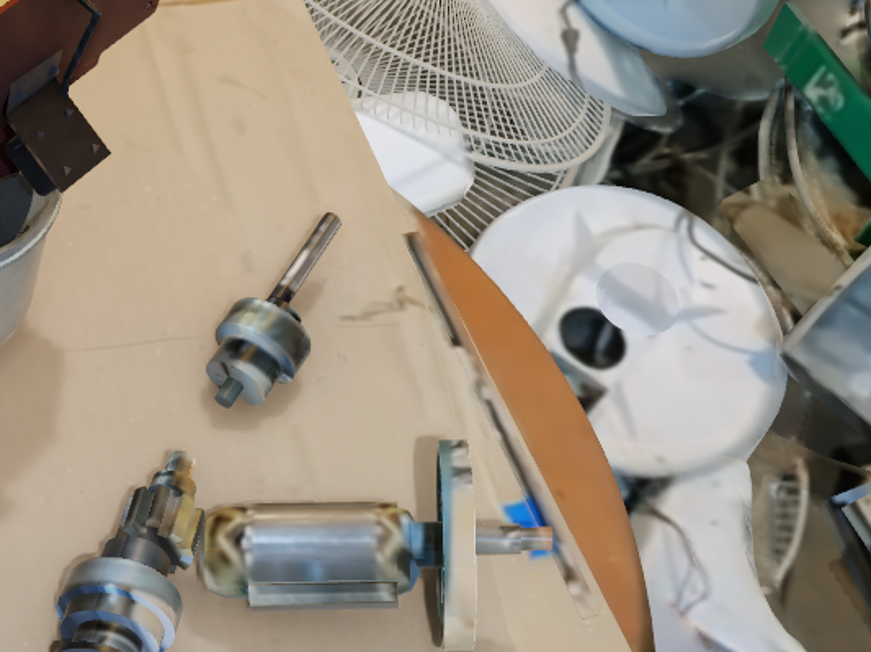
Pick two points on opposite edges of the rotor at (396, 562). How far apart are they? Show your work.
Physical span ≈ 11.0 cm
Edge pixels: (250, 609), (519, 524)
Span in the image = √((519 − 250)² + (609 − 524)²) = 282 px
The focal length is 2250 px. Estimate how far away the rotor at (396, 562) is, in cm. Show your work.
Depth = focal length × physical span / span in the image = 2250 × 11.0 / 282 = 87.8 cm
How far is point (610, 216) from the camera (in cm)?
180.2
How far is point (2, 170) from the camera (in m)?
0.903
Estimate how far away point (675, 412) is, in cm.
170.3
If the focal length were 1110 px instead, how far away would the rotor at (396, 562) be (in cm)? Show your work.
Depth = focal length × physical span / span in the image = 1110 × 11.0 / 282 = 43.3 cm
